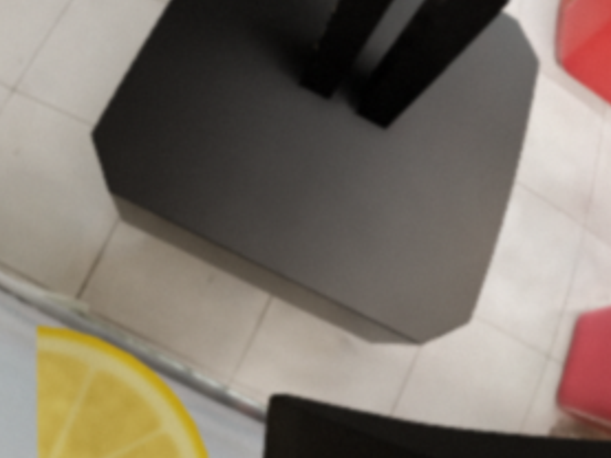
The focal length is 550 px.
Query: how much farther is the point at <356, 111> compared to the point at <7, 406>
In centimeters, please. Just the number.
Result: 72.4
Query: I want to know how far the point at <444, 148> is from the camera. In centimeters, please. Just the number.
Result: 82.5
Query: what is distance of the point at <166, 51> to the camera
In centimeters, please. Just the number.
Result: 75.0
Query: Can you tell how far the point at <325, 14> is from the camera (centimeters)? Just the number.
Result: 82.3
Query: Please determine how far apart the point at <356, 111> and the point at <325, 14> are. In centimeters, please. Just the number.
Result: 16.7
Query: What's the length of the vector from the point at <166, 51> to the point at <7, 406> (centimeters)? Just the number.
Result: 74.7
